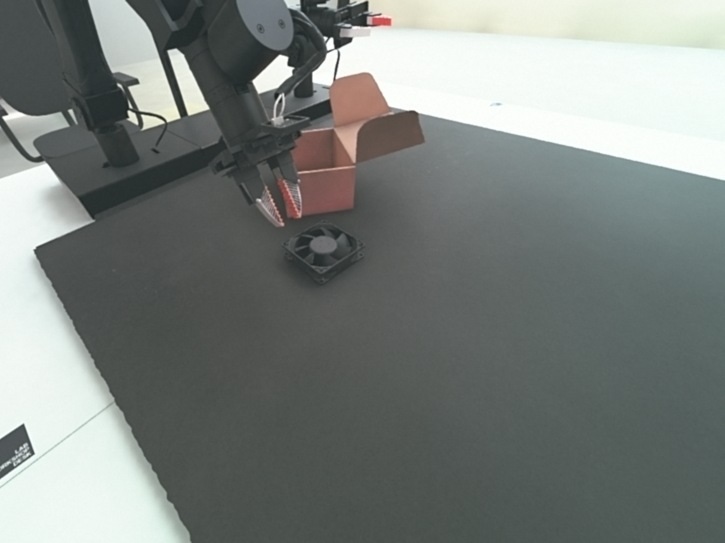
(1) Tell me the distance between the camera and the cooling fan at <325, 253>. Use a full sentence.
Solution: The camera sees the cooling fan at <325, 253> at a depth of 43.6 cm.
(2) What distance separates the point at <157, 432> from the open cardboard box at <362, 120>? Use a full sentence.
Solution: The straight-line distance between the point at <157, 432> and the open cardboard box at <362, 120> is 61.7 cm.
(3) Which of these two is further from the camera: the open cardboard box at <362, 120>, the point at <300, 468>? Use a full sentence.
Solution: Ranking the open cardboard box at <362, 120> and the point at <300, 468> by depth, the farther comes out as the open cardboard box at <362, 120>.
